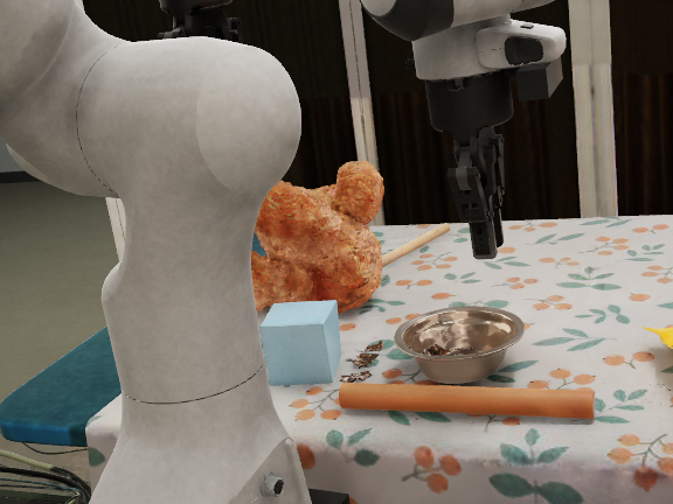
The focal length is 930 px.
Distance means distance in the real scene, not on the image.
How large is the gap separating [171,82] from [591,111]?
1193 millimetres

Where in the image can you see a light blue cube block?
(300, 352)

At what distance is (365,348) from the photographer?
1.07 m

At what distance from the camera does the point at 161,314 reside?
2.080 feet

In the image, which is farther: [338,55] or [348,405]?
[338,55]

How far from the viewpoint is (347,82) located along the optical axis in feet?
6.04

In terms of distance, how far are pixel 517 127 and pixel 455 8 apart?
1052mm

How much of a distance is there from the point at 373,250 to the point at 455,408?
346mm

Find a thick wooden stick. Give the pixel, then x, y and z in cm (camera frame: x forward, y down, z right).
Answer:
(389, 401), at (89.9, 14.5, 5.1)

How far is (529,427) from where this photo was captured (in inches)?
33.23

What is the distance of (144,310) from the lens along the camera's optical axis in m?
0.64

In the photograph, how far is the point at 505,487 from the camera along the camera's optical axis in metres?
0.82

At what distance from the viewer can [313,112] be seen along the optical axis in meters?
1.85

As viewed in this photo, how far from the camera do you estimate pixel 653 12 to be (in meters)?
1.60

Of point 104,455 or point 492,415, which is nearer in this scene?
point 492,415

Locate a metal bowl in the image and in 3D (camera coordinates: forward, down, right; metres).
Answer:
[498,335], at (0.992, 0.089, 0.173)

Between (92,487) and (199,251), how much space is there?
49.0 cm

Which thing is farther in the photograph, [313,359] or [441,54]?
[313,359]

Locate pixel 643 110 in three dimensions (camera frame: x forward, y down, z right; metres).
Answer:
(1.637, -0.250, 0.539)

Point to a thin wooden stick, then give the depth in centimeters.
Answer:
(439, 231), 143.5 centimeters

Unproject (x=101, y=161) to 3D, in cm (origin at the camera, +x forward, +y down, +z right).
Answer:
(60.6, -5.9, -15.5)
